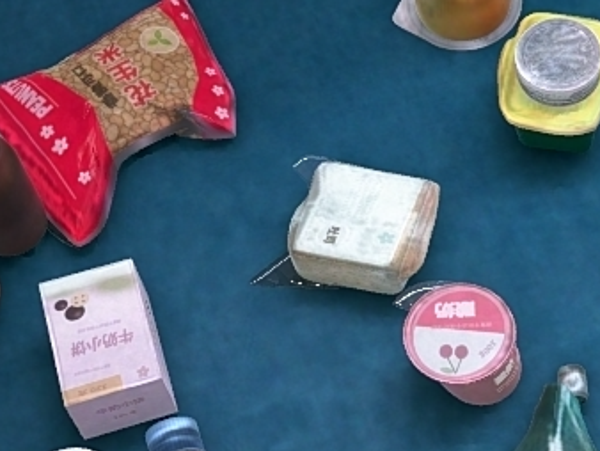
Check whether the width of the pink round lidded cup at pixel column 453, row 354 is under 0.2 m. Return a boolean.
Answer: True
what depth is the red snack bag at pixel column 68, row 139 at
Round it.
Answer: 1.4 m.
